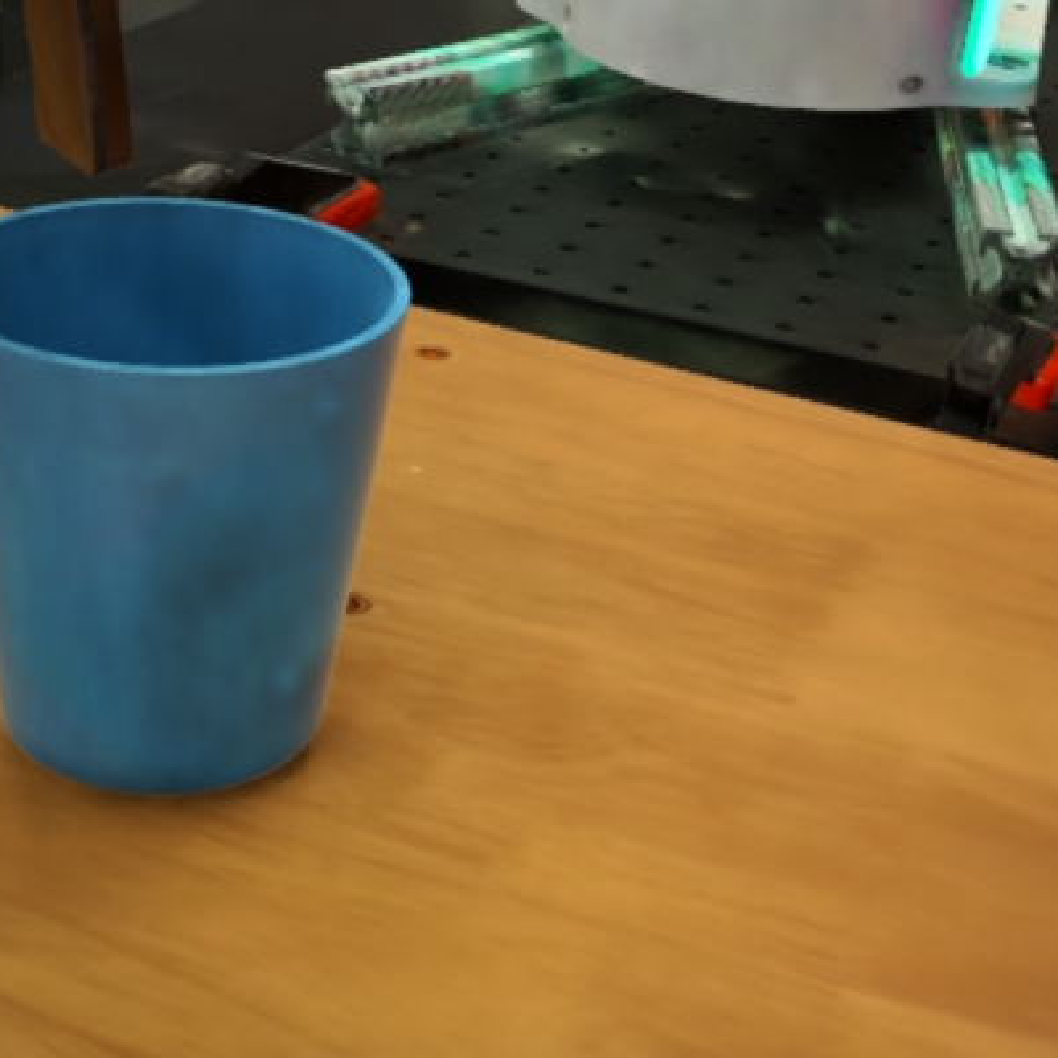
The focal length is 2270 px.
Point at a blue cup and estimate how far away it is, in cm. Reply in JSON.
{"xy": [204, 419], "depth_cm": 33.7}
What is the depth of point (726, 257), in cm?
70.5
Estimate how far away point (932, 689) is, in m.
0.435
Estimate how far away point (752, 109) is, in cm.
85.5
